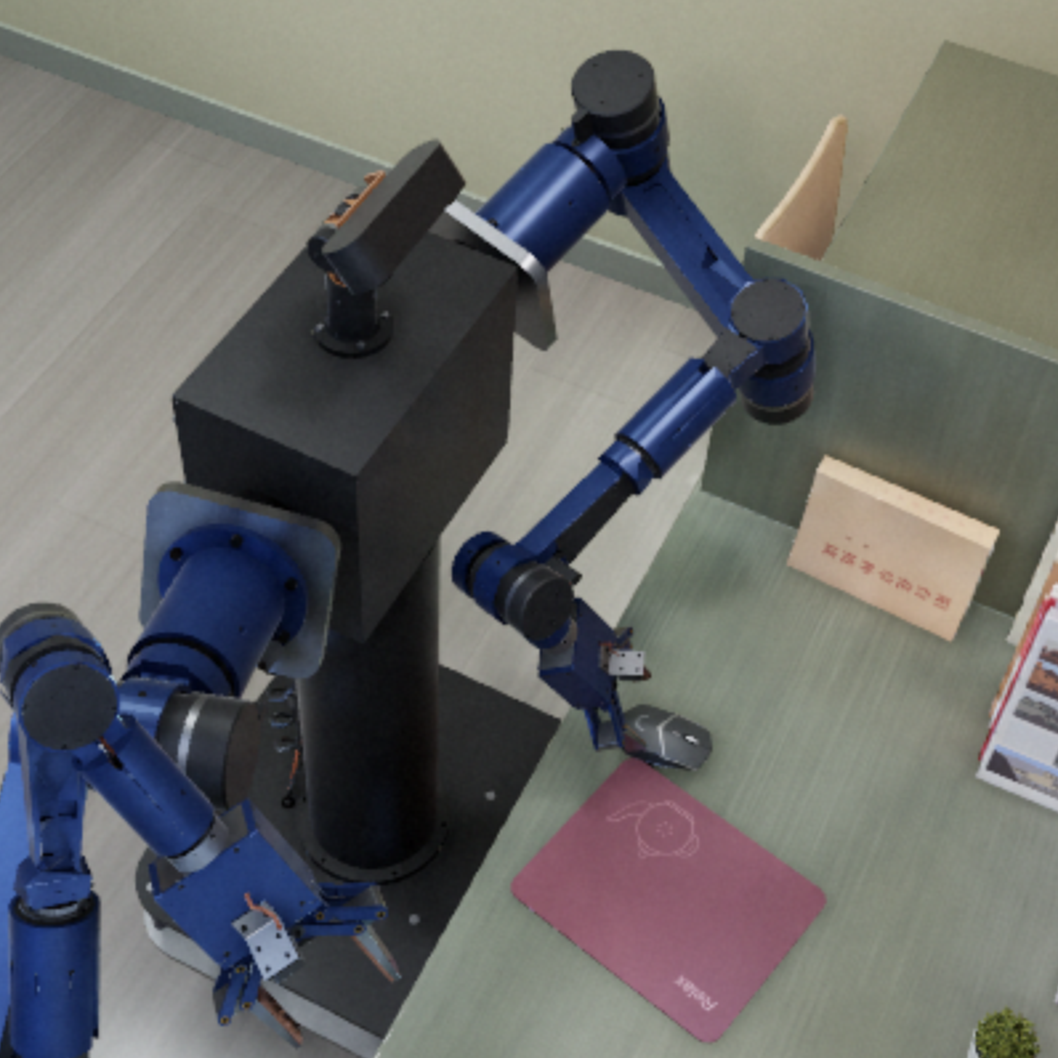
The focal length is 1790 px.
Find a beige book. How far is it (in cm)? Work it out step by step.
Location: (926, 546)
Edges: (805, 512), (977, 586)
Size in pixels = sqrt((977 - 805)^2 + (586 - 512)^2) = 187 px
Physical size ≈ 20.9 cm
Depth = focal length * physical size / size in pixels = 1790 * 20.9 / 187 = 200.1 cm
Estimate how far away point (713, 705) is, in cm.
196.2
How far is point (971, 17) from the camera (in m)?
2.701
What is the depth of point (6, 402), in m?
3.140
